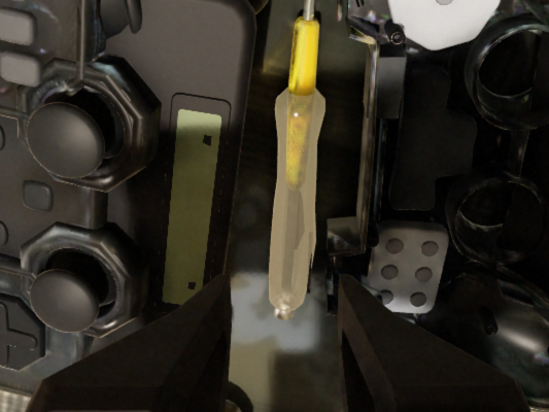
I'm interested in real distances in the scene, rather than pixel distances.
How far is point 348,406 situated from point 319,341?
107 millimetres

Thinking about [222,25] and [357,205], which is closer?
[222,25]

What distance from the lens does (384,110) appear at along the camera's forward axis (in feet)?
0.67

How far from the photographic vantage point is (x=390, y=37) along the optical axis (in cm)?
19.4

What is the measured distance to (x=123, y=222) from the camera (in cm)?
20.0

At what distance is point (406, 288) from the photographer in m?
0.24

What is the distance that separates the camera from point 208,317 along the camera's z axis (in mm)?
143

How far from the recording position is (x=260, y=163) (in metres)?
0.23

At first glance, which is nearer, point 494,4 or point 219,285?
point 219,285

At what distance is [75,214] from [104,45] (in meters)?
0.05

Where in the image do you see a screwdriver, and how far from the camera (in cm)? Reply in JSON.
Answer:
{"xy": [289, 213], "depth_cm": 22.6}

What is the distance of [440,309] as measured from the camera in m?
0.25

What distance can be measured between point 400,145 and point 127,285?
88mm

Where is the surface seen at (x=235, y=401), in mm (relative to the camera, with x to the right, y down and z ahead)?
(-15, 75, 281)

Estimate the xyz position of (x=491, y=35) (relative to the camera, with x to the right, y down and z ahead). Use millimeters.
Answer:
(59, -47, 198)

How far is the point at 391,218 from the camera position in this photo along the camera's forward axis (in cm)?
23.4

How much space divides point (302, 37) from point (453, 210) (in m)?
0.07
